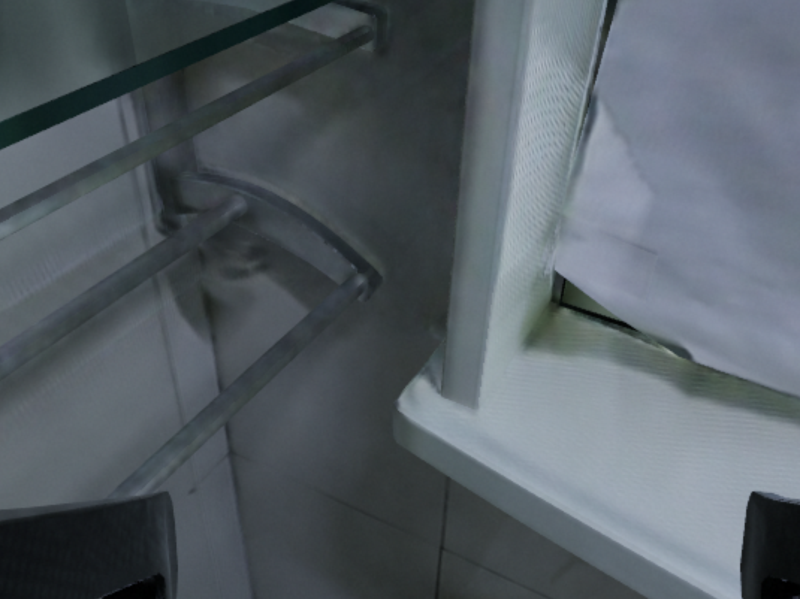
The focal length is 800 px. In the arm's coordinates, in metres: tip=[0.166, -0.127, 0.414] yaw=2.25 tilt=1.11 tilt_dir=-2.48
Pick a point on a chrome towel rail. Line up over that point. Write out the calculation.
Chrome towel rail: pixel (242, 200)
Going straight down, the gripper lands: below the picture
Error right in the picture: about -0.092 m
Error up in the picture: about 0.319 m
Picture right, in the arm's axes = (cos(yaw), sin(yaw)) = (cos(2.25), sin(2.25)) = (-0.628, 0.778)
Picture up, in the arm's axes = (-sin(yaw), cos(yaw)) = (-0.778, -0.628)
Move = error right * picture right + error up * picture up = -0.092 * (-0.628, 0.778) + 0.319 * (-0.778, -0.628) = (-0.190, -0.272) m
Target = tip + move = (0.166, -0.127) + (-0.190, -0.272) = (-0.024, -0.399) m
Distance to move = sqrt((-0.190)^2 + (-0.272)^2) = 0.332 m
Lined up already (within 0.02 m)? 0.332 >= 0.02, so no
